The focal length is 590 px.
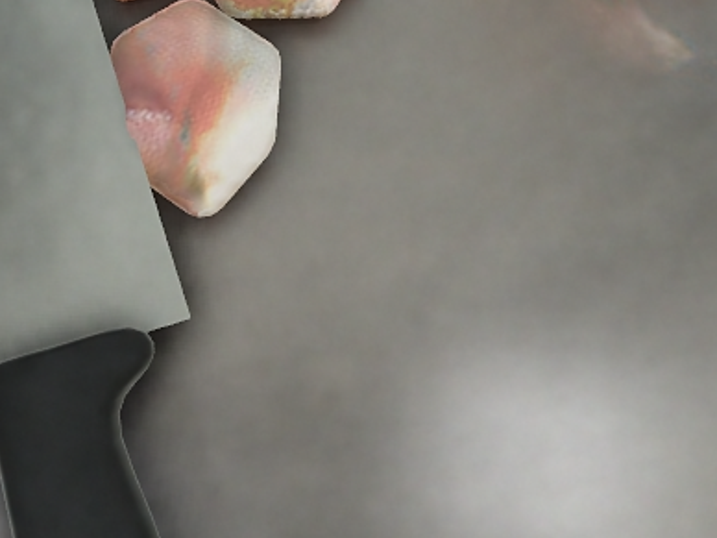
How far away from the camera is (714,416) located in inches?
7.13

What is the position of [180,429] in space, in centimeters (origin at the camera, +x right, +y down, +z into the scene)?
(-4.6, 4.1, 14.6)

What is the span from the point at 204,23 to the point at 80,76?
3.6cm

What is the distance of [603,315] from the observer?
178mm

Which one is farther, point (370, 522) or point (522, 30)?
point (522, 30)

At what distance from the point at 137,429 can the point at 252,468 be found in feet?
0.101

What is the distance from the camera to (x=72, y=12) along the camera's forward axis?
0.147 meters

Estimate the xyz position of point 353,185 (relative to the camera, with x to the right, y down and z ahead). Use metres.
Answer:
(-0.002, -0.024, 0.168)

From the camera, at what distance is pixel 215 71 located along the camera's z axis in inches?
5.98

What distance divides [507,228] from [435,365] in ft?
0.150

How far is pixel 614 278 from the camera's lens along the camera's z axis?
0.595 feet

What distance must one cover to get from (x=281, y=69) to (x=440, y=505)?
129 millimetres

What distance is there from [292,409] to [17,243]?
8.0cm

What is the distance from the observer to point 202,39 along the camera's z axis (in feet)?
0.501

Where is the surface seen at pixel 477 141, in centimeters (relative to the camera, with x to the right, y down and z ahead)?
(3.4, -3.8, 17.9)

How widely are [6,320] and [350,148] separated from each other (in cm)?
10.0

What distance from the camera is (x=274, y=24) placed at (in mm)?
170

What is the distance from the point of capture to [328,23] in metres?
0.174

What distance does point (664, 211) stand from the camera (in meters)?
0.189
